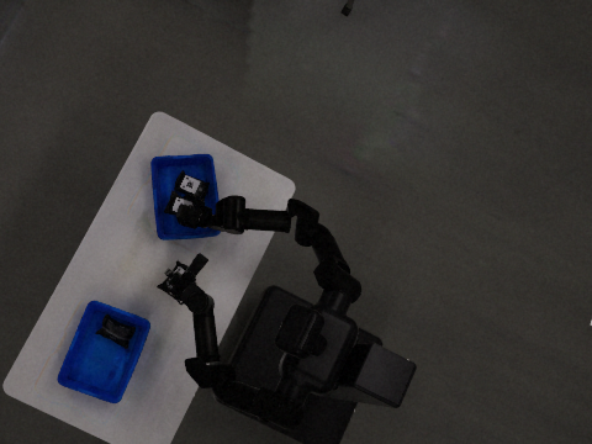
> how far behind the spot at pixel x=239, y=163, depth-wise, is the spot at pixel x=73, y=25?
~0.72 m
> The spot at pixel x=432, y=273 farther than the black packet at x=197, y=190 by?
~0.98 m
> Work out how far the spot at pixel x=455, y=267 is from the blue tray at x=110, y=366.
~1.91 m
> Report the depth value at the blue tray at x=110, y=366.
~3.02 m
